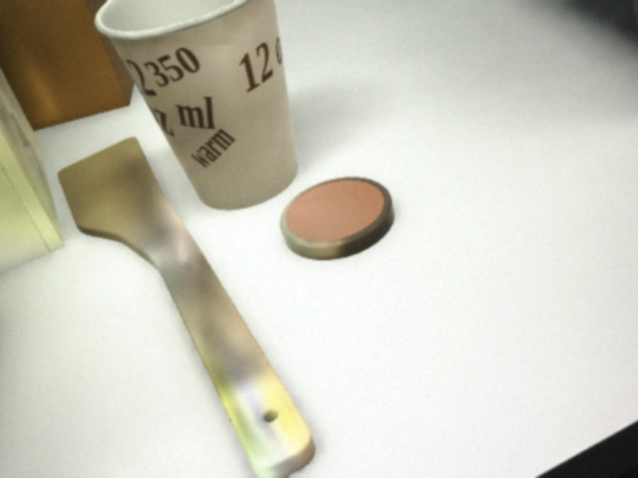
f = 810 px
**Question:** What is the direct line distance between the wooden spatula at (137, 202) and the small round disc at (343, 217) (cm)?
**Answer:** 13.0

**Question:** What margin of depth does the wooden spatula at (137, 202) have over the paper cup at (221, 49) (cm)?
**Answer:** 8.2

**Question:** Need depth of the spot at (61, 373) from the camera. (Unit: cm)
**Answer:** 36.8

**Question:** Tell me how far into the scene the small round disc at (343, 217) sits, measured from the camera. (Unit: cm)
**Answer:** 39.4

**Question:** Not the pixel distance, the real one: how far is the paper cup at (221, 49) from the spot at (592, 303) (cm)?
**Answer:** 19.8

